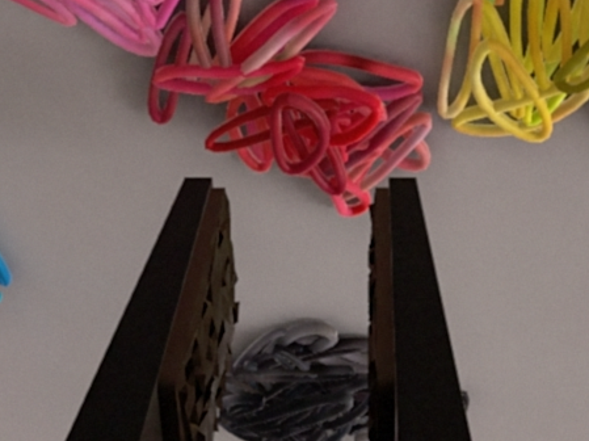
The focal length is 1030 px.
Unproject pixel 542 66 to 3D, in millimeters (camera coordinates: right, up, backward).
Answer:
(41, 26, -169)

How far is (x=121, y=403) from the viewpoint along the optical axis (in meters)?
0.109

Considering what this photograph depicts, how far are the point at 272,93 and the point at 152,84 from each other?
0.022m

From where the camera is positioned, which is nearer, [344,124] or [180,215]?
[180,215]

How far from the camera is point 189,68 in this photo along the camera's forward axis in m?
0.177

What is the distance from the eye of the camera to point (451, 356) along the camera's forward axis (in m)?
0.113

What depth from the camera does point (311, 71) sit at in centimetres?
17.6

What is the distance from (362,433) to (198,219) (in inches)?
5.64

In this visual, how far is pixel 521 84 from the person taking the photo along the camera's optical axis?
0.562ft

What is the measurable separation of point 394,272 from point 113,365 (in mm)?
36

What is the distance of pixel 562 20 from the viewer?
15.9cm

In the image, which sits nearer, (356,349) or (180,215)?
(180,215)

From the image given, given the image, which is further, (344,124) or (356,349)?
(356,349)

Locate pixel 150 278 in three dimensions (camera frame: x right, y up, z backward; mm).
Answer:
(-18, -7, -129)

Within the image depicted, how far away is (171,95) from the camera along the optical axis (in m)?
0.184

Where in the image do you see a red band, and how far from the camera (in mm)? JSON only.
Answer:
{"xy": [322, 143], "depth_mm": 179}

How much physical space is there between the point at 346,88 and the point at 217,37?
23mm

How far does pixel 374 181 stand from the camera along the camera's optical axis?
194 millimetres
